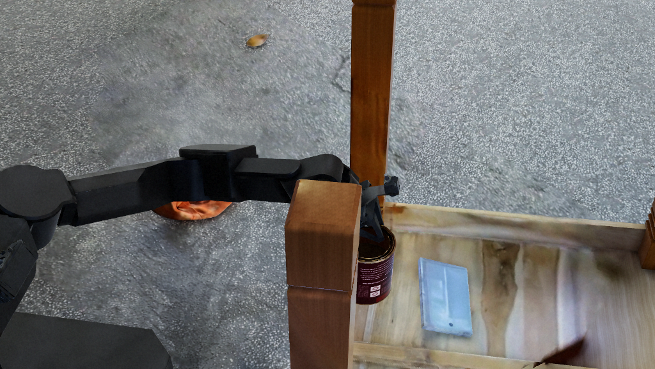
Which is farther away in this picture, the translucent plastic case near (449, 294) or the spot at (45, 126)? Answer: spot at (45, 126)
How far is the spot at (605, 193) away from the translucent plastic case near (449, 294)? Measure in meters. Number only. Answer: 1.1
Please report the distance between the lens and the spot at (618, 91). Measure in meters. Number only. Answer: 2.8
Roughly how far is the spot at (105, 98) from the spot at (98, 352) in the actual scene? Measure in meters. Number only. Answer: 1.3
